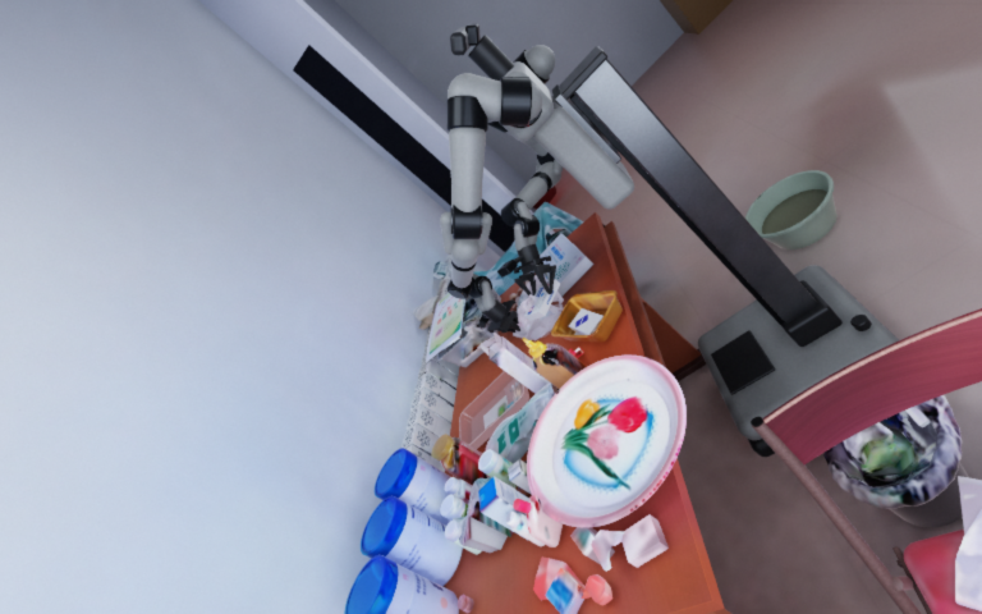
<question>Edge to edge, how wide is the flowered dish at 641,408? Measure in cm.</question>
<answer>About 34.1 centimetres</answer>
<question>Estimate the true distance between the pale green bucket at 801,196 and the flowered dish at 641,408. Measure in cm.</question>
<answer>About 162.0 centimetres</answer>
